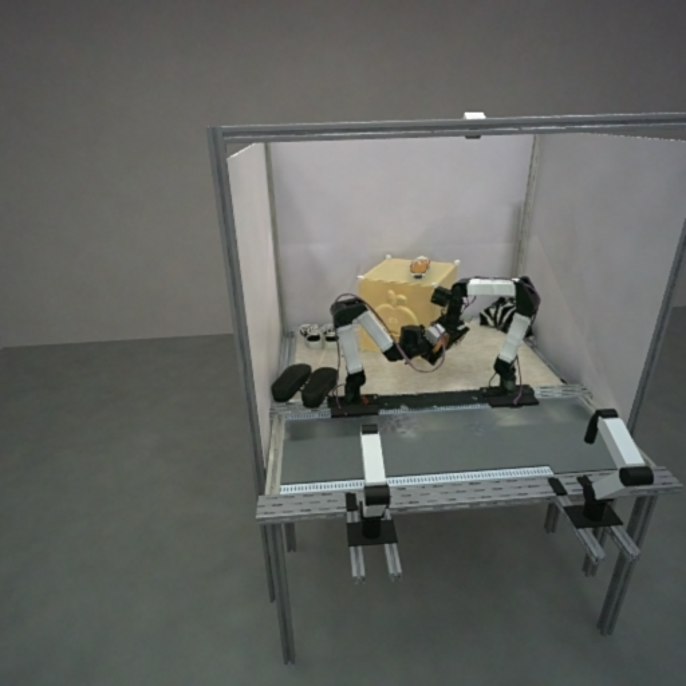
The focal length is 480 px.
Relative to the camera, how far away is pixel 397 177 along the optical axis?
2.295 m

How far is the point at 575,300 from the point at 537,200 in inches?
23.36

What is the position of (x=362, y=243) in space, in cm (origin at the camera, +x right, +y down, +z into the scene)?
(9.8, -50.1, 242.5)

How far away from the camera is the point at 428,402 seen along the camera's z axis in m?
1.859

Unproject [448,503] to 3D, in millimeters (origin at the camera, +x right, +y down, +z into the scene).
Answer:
(300, 457, 1378)

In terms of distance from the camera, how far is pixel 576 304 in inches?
77.45

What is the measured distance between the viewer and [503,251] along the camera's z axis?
2475 millimetres

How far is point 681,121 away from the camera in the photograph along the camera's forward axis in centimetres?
126.2

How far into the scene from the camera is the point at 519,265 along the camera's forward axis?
2.482 meters

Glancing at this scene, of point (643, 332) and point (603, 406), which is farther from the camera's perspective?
point (603, 406)

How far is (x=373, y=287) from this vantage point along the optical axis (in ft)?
7.023

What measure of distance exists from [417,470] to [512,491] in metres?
0.282

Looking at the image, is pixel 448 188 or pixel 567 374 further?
pixel 448 188

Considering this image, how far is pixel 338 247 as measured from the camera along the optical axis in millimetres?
2429

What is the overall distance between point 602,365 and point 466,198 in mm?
1025

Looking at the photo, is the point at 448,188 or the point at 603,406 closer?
the point at 603,406

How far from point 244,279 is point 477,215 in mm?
1451
